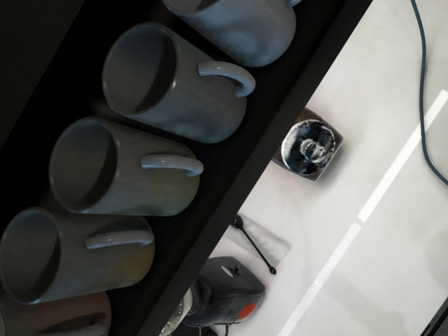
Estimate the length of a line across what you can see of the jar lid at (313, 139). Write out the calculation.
Real span ~ 12.7 cm
Endpoints: (293, 171), (324, 123)
Apparent span = sqrt((324 - 293)**2 + (171 - 123)**2) = 57 px
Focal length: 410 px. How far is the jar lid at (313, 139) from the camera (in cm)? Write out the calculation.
Depth = focal length * real span / apparent span = 410 * 12.7 / 57 = 91.4 cm
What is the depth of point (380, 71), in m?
1.041
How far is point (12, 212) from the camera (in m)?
0.529
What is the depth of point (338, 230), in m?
1.019
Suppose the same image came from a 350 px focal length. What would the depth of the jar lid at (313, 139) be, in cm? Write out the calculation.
Depth = focal length * real span / apparent span = 350 * 12.7 / 57 = 78.0 cm
